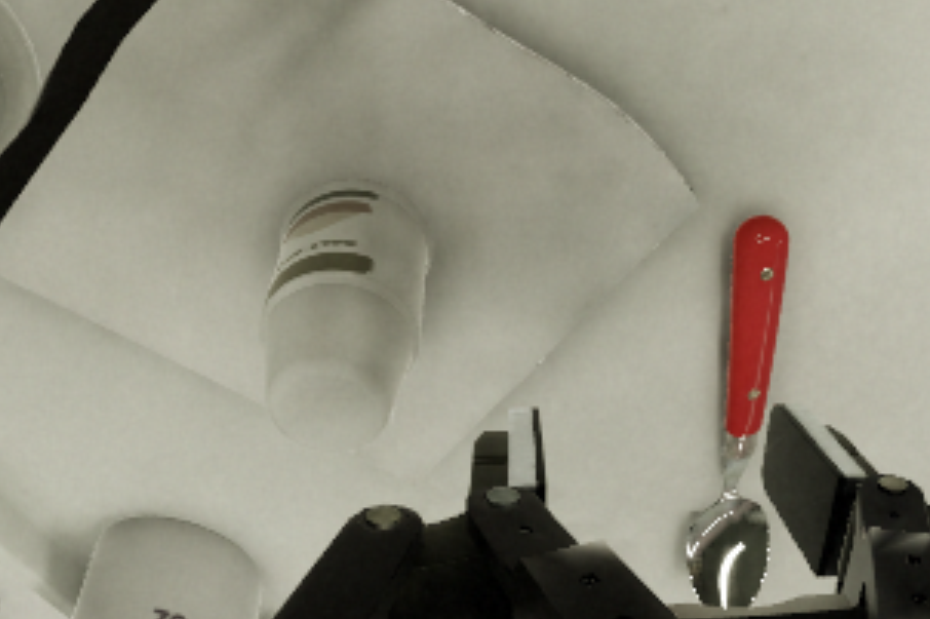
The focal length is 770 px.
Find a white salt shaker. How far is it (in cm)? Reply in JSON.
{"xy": [315, 321], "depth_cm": 16.0}
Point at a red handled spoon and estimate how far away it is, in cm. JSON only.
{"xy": [722, 558], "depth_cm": 32.0}
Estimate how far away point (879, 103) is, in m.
0.191
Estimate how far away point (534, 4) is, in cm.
17.4
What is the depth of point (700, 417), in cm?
27.2
